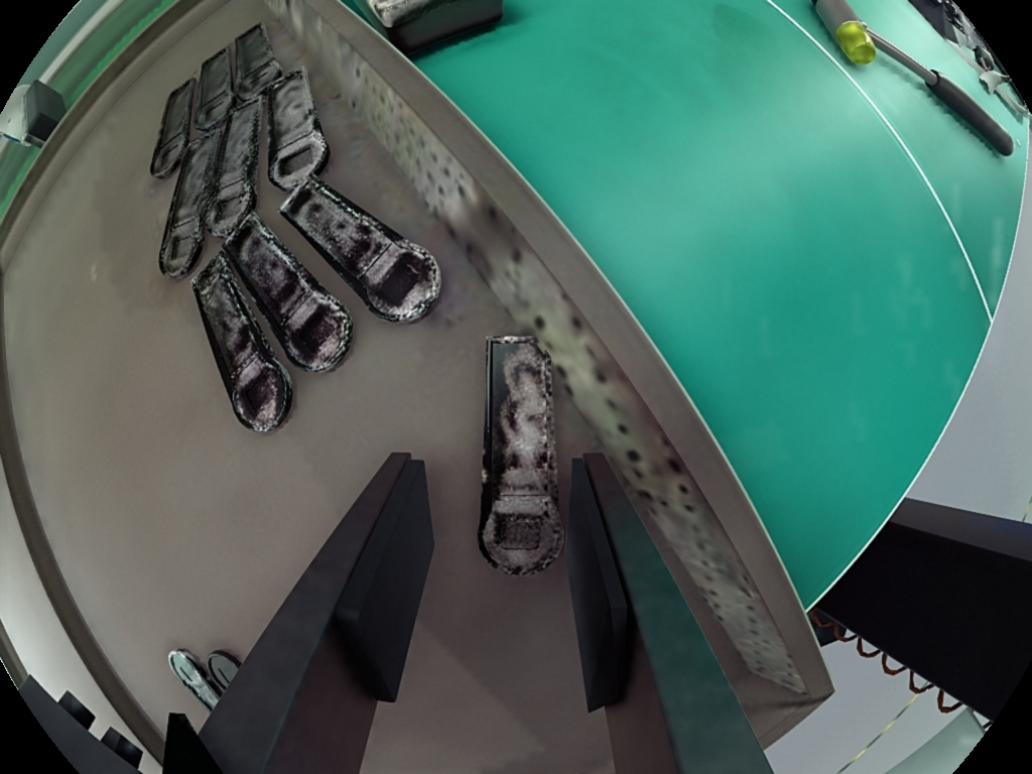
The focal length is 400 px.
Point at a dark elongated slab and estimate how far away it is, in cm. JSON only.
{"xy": [530, 492], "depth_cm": 9.0}
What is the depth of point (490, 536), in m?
0.089
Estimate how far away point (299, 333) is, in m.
0.091
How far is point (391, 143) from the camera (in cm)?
9.1
